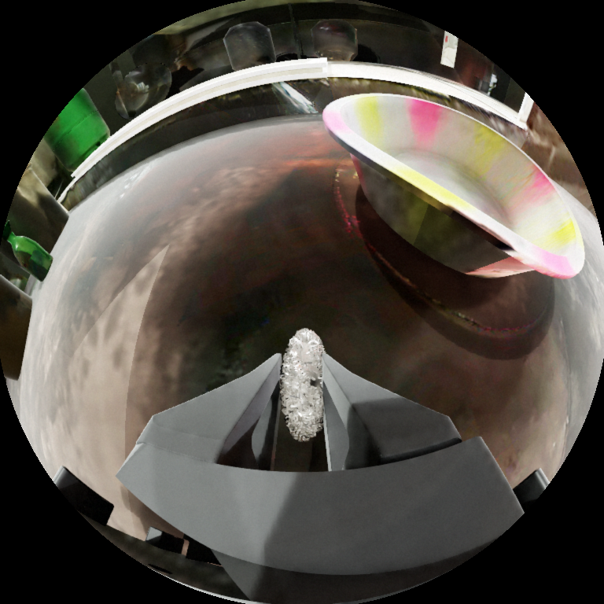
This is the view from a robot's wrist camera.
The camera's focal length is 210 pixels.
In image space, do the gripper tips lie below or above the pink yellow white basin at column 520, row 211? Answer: below
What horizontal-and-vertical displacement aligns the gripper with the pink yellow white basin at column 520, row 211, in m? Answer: right: 0.300 and up: 0.129
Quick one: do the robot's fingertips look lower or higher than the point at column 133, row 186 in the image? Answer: lower
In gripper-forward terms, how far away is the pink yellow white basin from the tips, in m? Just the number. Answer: 0.103
